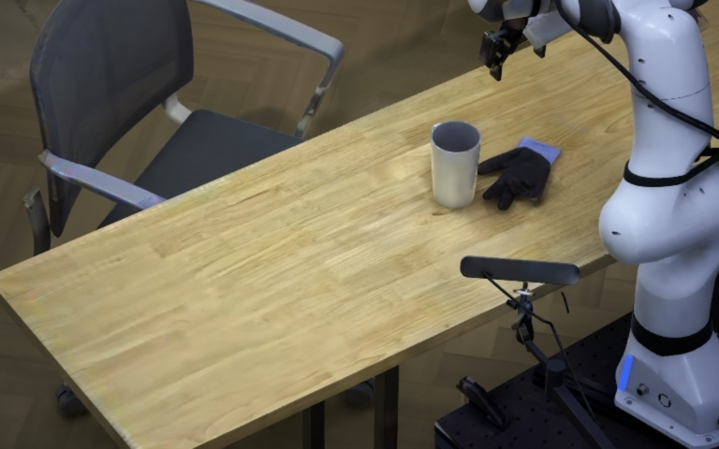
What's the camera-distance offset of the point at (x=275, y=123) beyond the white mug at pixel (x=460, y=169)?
roughly 1.30 meters
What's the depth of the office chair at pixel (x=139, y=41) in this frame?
roughly 5.00 meters
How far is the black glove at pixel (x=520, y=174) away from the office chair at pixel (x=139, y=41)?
roughly 0.80 meters
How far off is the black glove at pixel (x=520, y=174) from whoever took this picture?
roughly 4.65 meters
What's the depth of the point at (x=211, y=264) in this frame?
roughly 4.49 meters
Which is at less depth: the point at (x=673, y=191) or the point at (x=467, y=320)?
the point at (x=673, y=191)
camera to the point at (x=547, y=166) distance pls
roughly 4.66 meters
